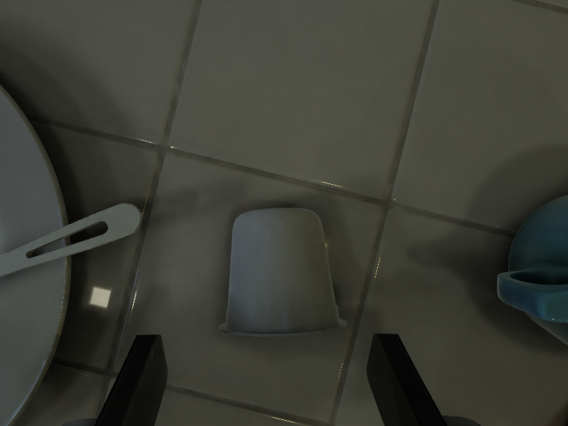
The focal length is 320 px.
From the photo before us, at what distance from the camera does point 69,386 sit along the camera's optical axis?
0.145 meters

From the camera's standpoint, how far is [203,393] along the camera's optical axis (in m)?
0.151

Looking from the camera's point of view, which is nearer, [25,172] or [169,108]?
[25,172]

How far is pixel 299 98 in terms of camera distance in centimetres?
15.4

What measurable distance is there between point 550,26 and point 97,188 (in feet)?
0.762

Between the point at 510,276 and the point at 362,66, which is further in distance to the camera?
the point at 362,66

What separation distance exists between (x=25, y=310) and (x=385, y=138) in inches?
6.97

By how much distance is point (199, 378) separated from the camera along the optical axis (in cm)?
15.0

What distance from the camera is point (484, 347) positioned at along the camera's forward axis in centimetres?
16.2

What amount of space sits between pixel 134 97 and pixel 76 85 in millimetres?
28

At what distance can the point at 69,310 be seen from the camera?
5.72 inches

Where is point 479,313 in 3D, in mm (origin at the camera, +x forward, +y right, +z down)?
(161, 94, 49)

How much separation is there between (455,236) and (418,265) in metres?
0.023

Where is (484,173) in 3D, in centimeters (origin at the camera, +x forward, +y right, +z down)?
(16.1, 9.6, -1.9)

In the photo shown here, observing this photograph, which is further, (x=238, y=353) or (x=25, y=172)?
(x=238, y=353)

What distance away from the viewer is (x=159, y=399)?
10.1 cm

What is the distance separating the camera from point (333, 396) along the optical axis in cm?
15.6
